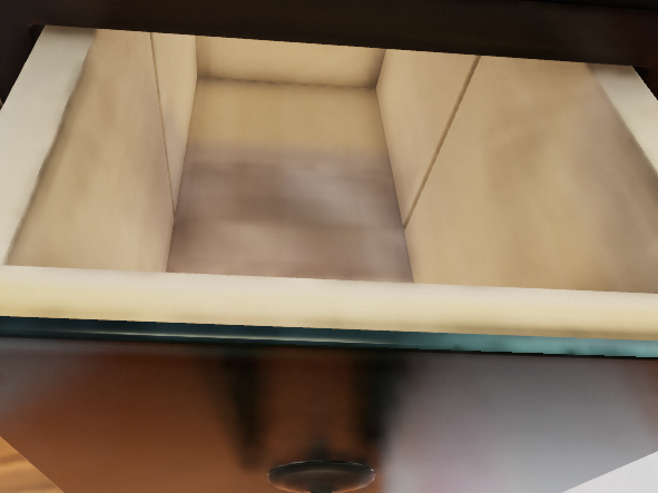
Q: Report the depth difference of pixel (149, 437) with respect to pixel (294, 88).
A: About -5.5 inches
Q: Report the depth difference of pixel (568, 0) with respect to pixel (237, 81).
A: About -5.1 inches
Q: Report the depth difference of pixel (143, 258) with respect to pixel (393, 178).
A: About -2.8 inches
